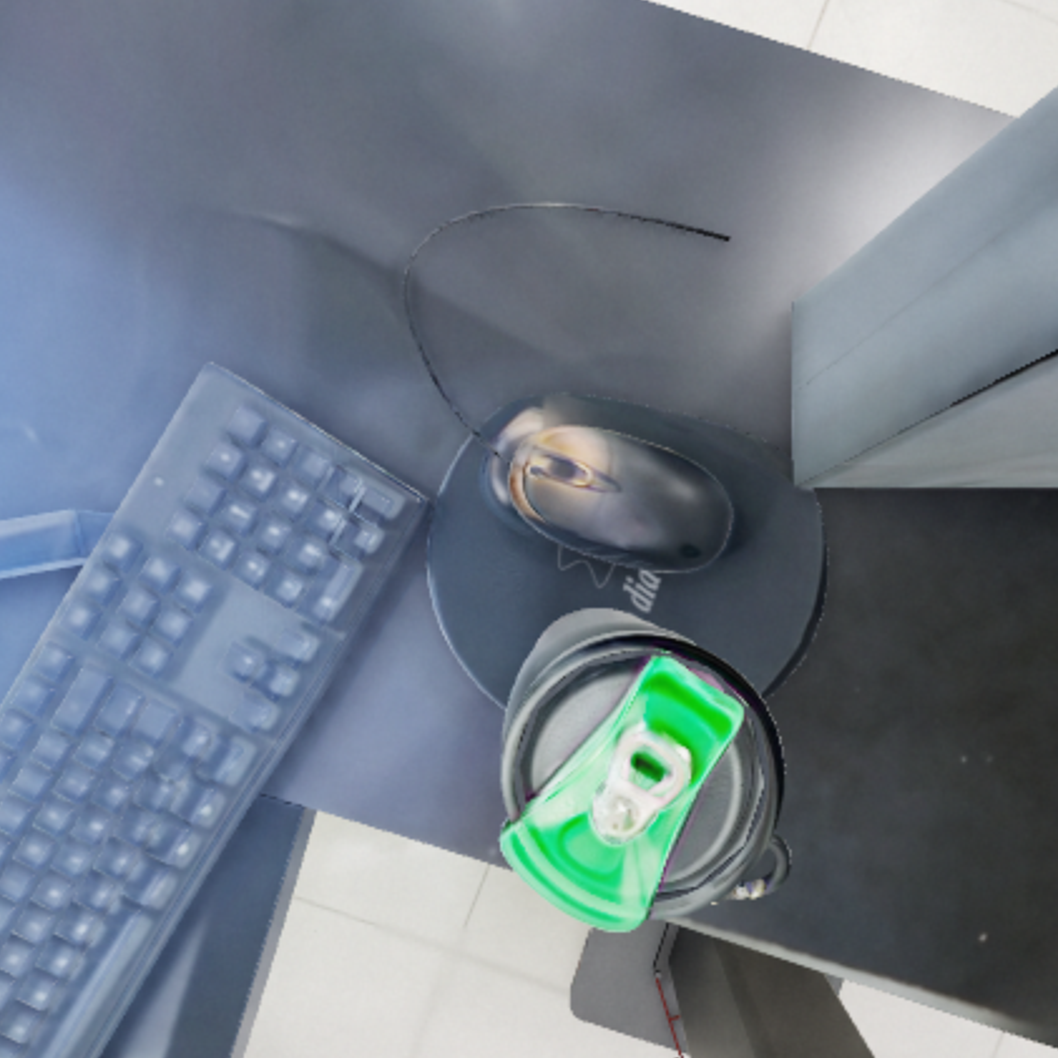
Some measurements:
> I'd like to know the width of the computer mouse at <629, 513>. I need it in millimetres. Reply in plain English.
Best guess: 62 mm.
> The computer mouse at <629, 513> length in millimetres? Reply in plain English.
I make the computer mouse at <629, 513> about 111 mm.
> How far apart, point to point, are the computer mouse at <629, 513> and the computer keyboard at <41, 895> in millimetres? Reply in plain English.
Looks like 337 mm.
